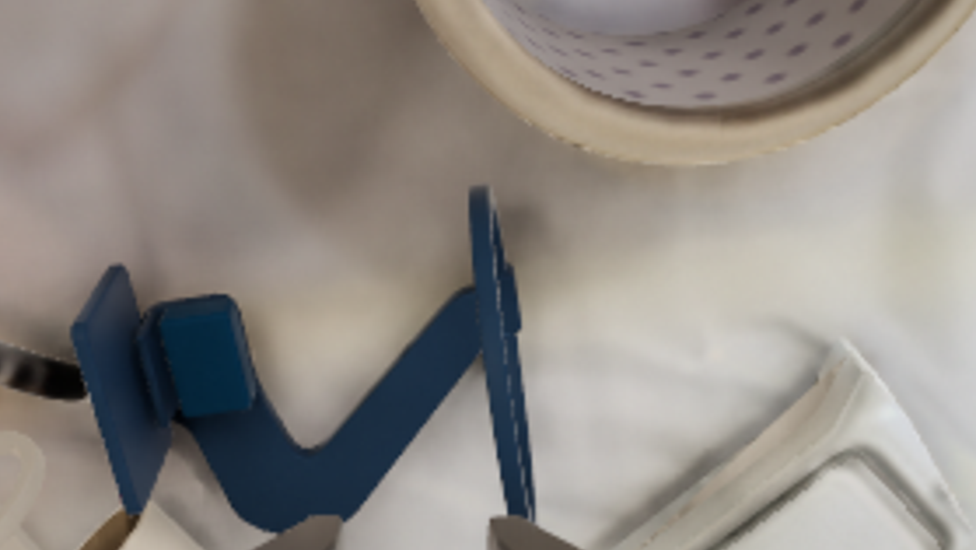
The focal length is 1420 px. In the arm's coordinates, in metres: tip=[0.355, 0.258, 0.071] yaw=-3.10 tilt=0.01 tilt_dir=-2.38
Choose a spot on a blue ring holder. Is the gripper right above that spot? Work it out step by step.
Blue ring holder: at (131, 394)
Spot straight below the gripper: (408, 250)
Gap right in the image ≈ -0.051 m
Gap up in the image ≈ -0.020 m
Image right, in the arm's axes = (cos(yaw), sin(yaw)) = (cos(-3.10), sin(-3.10)) = (-0.999, -0.042)
Image up, in the arm's axes = (-sin(yaw), cos(yaw)) = (0.042, -0.999)
Move = gap right × image right + gap up × image up = -0.051 × (-0.999, -0.042) + (-0.020) × (0.042, -0.999) = (0.050, 0.022) m
Goal = tip + move = (0.355, 0.258) + (0.050, 0.022) = (0.405, 0.280) m
Distance to move = √(0.050² + 0.022²) = 0.055 m
Lined up (within 0.02 m)? 0.055 ≥ 0.02, so no
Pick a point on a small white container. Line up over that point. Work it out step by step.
Small white container: at (806, 541)
Spot straight below the gripper: (408, 250)
Gap right in the image ≈ 0.077 m
Gap up in the image ≈ -0.051 m
Image right, in the arm's axes = (cos(yaw), sin(yaw)) = (cos(-3.10), sin(-3.10)) = (-0.999, -0.042)
Image up, in the arm's axes = (-sin(yaw), cos(yaw)) = (0.042, -0.999)
Move = gap right × image right + gap up × image up = 0.077 × (-0.999, -0.042) + (-0.051) × (0.042, -0.999) = (-0.079, 0.048) m
Goal = tip + move = (0.355, 0.258) + (-0.079, 0.048) = (0.276, 0.306) m
Distance to move = √((-0.079)² + 0.048²) = 0.092 m
Lined up already (within 0.02 m)? 0.092 ≥ 0.02, so no
